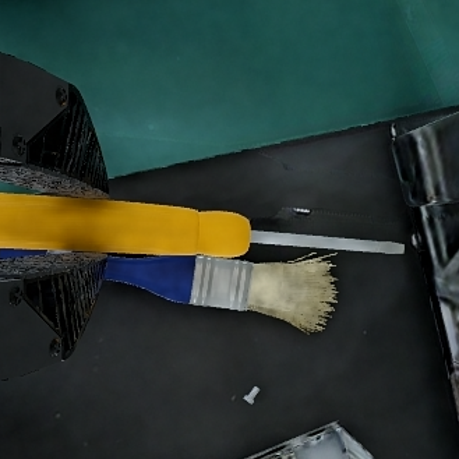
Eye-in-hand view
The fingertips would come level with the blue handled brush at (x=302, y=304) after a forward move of 7.3 centimetres.
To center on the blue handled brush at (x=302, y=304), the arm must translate right.
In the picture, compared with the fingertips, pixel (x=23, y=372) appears lower.
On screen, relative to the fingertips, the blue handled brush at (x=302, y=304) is lower.
